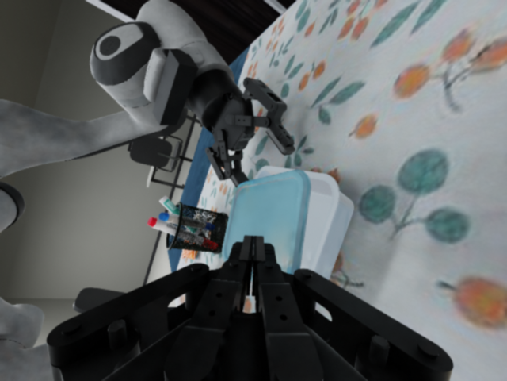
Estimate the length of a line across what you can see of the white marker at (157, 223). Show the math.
True span ~ 4.6 cm
Edge pixels: (148, 220), (175, 230)
Span in the image = sqrt((175 - 148)**2 + (230 - 220)**2) = 29 px
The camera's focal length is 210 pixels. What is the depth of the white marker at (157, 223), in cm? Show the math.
Depth = focal length * true span / span in the image = 210 * 4.6 / 29 = 33.3 cm
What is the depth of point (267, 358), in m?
0.063
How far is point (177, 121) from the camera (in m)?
0.305
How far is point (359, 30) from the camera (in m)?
0.247
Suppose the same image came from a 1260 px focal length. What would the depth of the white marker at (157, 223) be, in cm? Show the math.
Depth = focal length * true span / span in the image = 1260 * 4.6 / 29 = 199.9 cm
